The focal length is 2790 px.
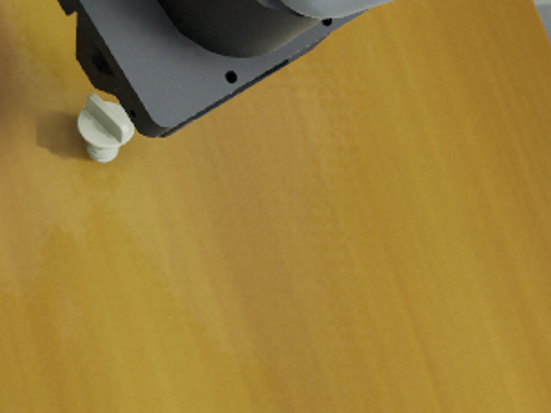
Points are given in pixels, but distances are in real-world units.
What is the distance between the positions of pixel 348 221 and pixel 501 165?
0.065 m

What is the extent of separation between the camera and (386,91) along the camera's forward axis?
3.384ft

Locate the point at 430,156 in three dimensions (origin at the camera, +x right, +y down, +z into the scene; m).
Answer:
(0.056, -0.018, 1.017)

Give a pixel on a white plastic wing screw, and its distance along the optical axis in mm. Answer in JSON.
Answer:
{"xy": [93, 125], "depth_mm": 980}

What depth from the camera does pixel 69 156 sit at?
39.03 inches

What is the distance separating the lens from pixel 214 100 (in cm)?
85.7

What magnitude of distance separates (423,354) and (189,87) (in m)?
0.161

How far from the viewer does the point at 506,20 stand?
1061 mm

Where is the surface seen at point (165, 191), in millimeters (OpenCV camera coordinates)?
(-39, -5, 989)

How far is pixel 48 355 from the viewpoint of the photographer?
941 millimetres

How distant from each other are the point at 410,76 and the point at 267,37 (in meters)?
0.202

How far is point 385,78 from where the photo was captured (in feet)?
3.395

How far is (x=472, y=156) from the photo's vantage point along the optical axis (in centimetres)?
102.0

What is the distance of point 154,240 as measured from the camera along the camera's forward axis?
97.6cm

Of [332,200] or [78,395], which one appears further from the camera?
[332,200]

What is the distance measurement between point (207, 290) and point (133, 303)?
0.027 metres
